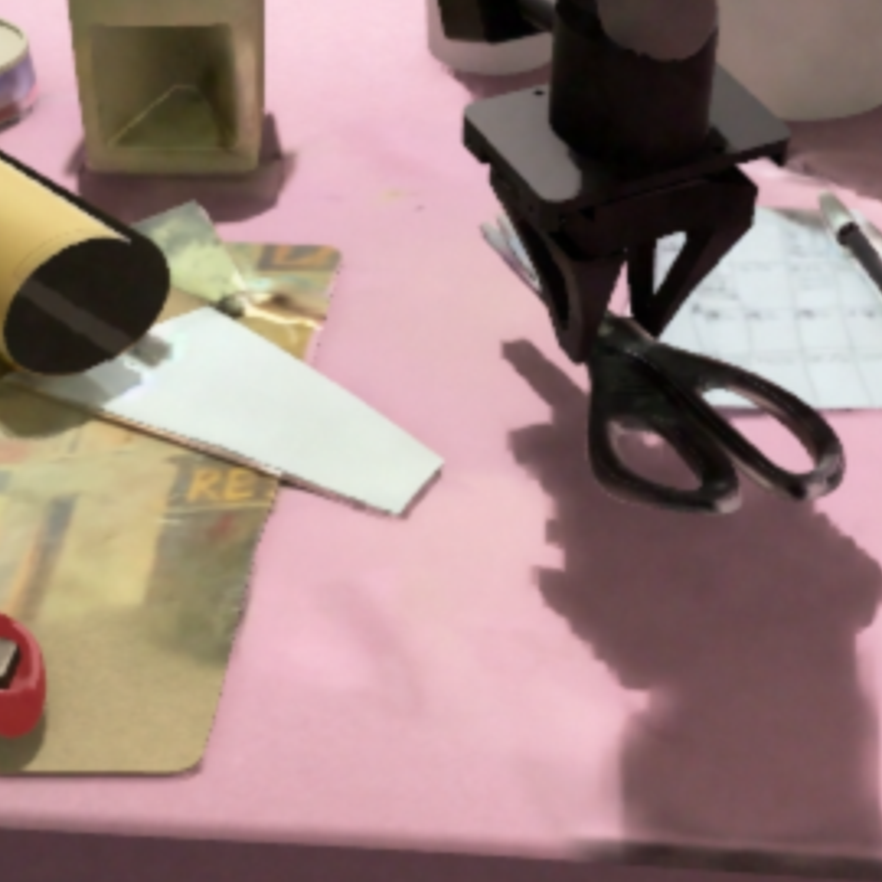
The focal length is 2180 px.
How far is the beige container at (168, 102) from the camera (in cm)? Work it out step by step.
Actual size ≈ 8.2 cm
Edges: (72, 42), (263, 42)
Apparent size = 263 - 72 = 191 px
Distance = focal length × actual size / apparent size = 2180 × 8.2 / 191 = 93.6 cm
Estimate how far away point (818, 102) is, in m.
1.078
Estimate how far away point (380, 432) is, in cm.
84.2
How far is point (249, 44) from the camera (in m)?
0.973
